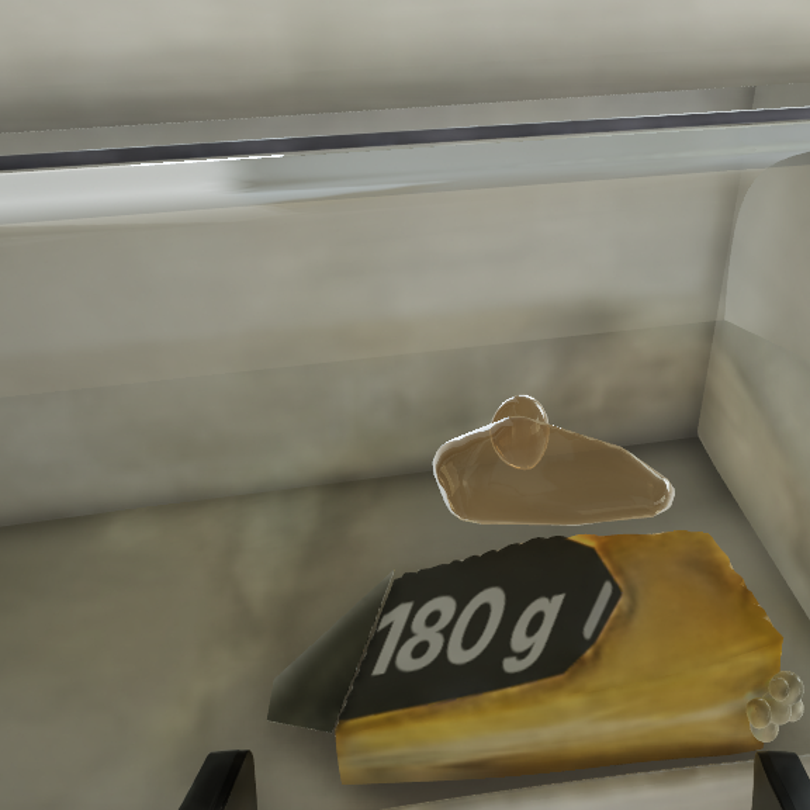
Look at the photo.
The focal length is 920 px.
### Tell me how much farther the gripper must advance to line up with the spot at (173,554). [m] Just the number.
0.076

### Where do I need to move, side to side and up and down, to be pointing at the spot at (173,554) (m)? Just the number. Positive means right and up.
(-0.088, +0.011)

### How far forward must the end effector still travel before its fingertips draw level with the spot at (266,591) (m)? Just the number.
0.065

